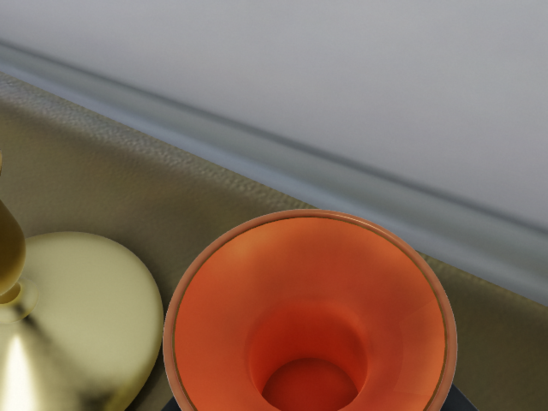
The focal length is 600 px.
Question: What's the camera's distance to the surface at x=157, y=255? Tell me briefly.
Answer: About 19.5 cm from the camera.

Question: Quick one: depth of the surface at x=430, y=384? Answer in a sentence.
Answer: Its depth is about 6.6 cm.

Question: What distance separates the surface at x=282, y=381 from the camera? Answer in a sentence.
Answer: It's about 9.4 cm away.

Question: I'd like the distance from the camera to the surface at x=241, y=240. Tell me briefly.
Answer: Looks like 7.9 cm.

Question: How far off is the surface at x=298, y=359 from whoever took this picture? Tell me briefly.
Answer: Roughly 9.7 cm from the viewpoint.

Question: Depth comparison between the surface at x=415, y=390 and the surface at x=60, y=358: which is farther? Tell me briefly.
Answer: the surface at x=60, y=358

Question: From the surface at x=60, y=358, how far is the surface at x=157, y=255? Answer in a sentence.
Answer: I get 4.9 cm.

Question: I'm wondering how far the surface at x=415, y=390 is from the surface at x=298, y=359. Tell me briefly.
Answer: About 3.2 cm apart.

